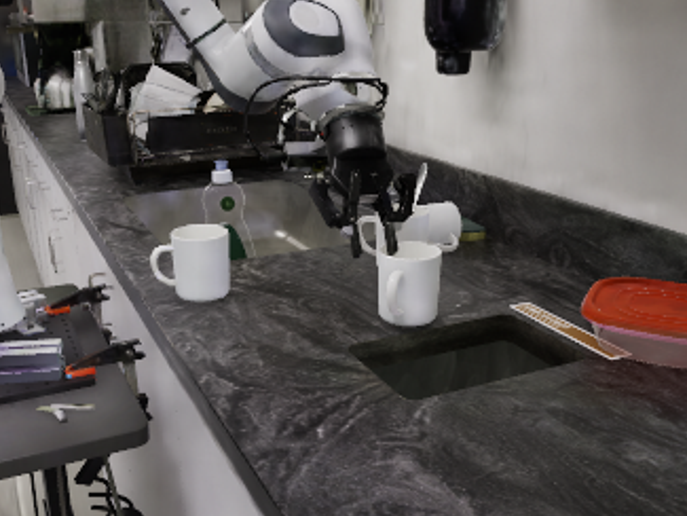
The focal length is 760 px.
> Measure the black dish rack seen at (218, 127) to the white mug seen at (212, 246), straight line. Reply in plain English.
approx 80.0 cm
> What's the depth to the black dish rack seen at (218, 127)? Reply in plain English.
The black dish rack seen at (218, 127) sits about 172.5 cm away.
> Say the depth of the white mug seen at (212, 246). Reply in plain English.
Roughly 98.6 cm from the viewpoint.
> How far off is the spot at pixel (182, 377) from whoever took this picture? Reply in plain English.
Close to 84.9 cm.
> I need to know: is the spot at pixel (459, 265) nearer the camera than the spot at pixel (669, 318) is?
nope
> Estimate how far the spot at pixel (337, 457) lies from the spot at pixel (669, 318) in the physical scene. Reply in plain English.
Somewhere around 41.9 cm.
